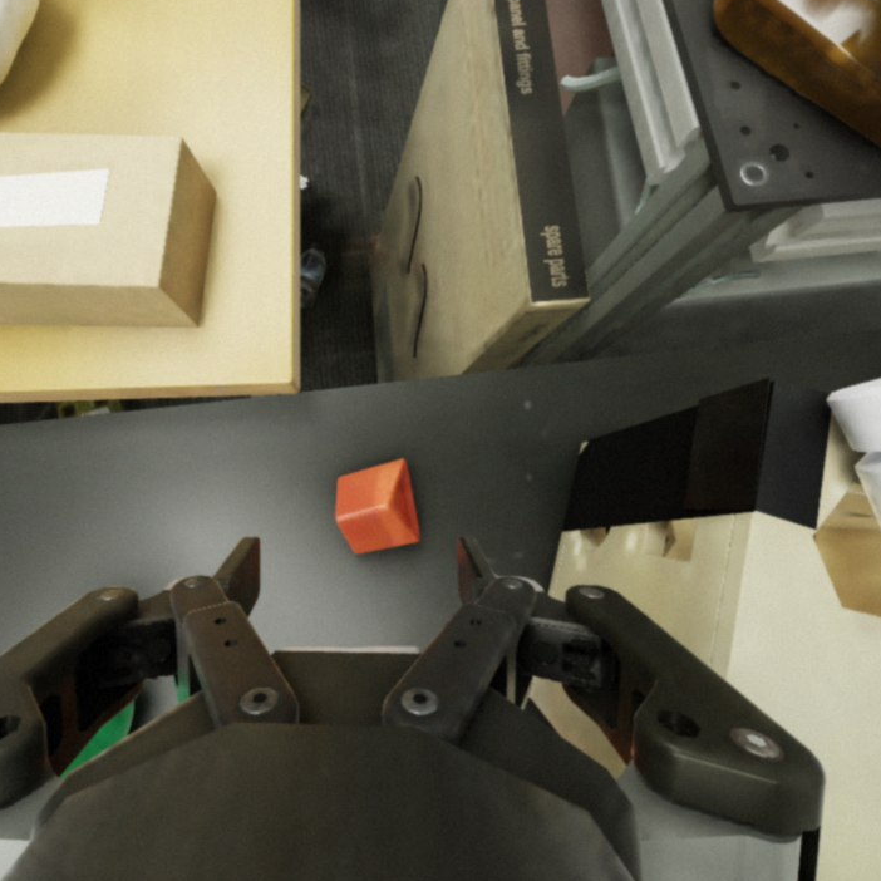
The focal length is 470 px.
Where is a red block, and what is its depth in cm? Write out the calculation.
Location: (375, 496)
Endpoints: (367, 469), (382, 548)
Apparent size = sqrt((382 - 367)**2 + (548 - 469)**2) = 80 px
Actual size ~ 4.4 cm
Distance = focal length * actual size / apparent size = 470 * 4.4 / 80 = 25.9 cm
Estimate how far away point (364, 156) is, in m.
1.153
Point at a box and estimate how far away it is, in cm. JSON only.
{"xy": [496, 190], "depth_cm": 43.2}
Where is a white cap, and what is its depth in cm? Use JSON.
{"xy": [877, 408], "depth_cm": 12.1}
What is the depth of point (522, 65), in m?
0.416
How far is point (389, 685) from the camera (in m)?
0.088
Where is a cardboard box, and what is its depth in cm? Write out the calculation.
Location: (142, 257)
Endpoints: (22, 324), (26, 133)
Apparent size = sqrt((26 - 22)**2 + (324 - 133)**2) = 191 px
Actual size ~ 10.0 cm
Distance = focal length * actual size / apparent size = 470 * 10.0 / 191 = 24.6 cm
